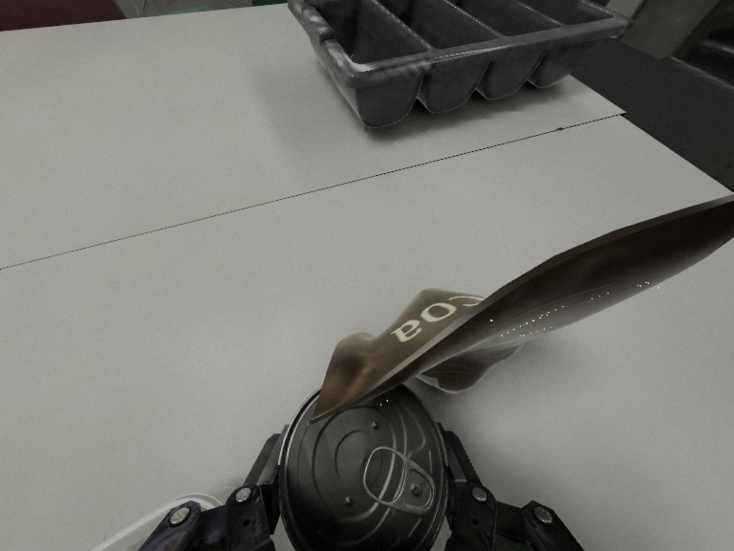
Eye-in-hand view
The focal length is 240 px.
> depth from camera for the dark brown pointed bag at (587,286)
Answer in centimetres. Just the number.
6.9
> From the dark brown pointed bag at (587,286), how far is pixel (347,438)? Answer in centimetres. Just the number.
11.3
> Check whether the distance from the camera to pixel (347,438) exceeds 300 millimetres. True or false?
false
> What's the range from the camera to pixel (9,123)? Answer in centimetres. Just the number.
39.9
